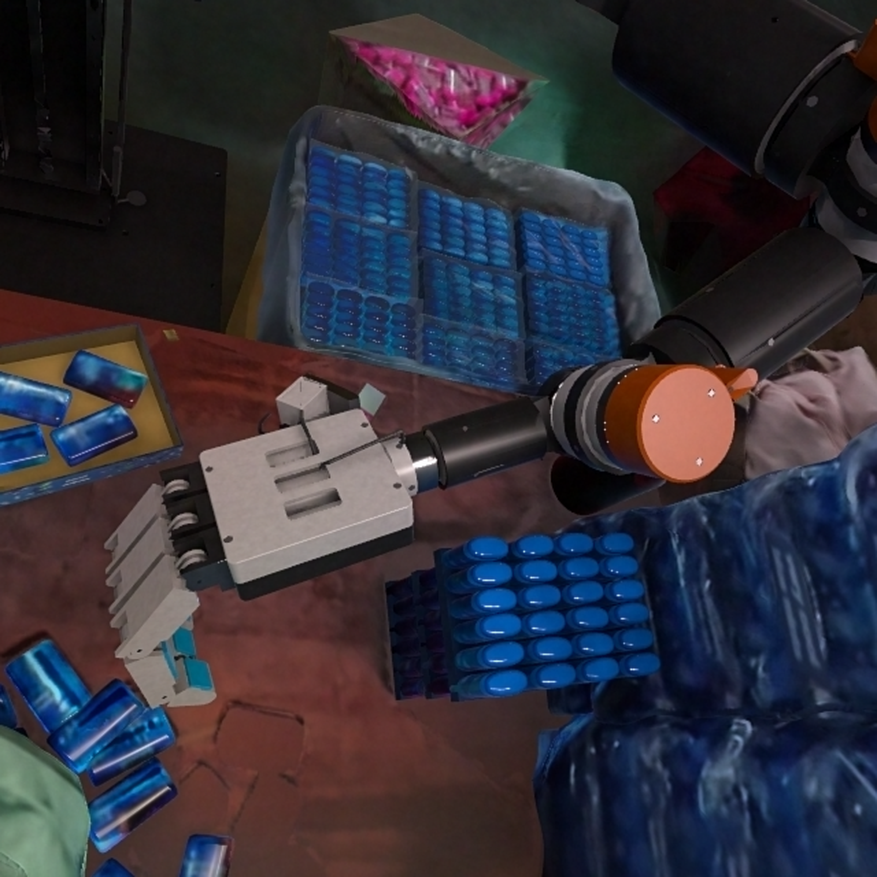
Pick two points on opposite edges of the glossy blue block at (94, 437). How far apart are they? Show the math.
Physical span ≈ 3.6 cm
Edges: (85, 416), (102, 453)
Apparent span = √((102 - 85)² + (453 - 416)²) = 41 px
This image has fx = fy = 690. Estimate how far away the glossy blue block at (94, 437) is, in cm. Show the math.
Distance = focal length · physical span / apparent span = 690 · 3.6 / 41 = 60.6 cm
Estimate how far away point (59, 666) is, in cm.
53.5
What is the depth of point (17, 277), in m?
0.99
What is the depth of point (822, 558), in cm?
46.9
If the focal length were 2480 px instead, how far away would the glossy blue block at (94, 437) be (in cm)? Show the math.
Distance = focal length · physical span / apparent span = 2480 · 3.6 / 41 = 217.8 cm
